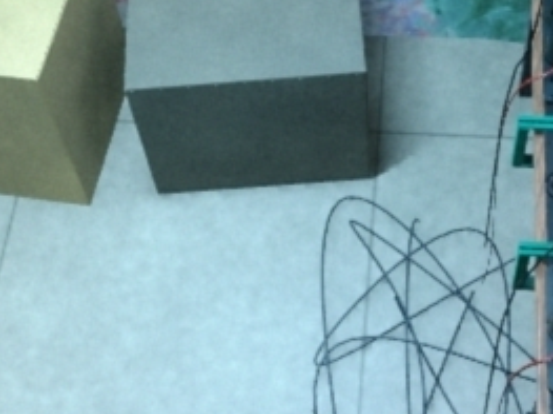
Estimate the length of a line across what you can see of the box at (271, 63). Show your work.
Real size ≈ 49.9 cm
Edges: (124, 75), (365, 56)
Size in the image = √((365 - 124)² + (75 - 56)²) = 242 px
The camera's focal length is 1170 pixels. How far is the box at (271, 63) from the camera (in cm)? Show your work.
Distance from the camera = focal length × real size / size in the image = 1170 × 49.9 / 242 = 241.3 cm
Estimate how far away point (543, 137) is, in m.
1.909
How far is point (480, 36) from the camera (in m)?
2.946
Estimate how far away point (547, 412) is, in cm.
166.8
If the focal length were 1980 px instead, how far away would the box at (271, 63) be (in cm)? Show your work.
Distance from the camera = focal length × real size / size in the image = 1980 × 49.9 / 242 = 408.3 cm
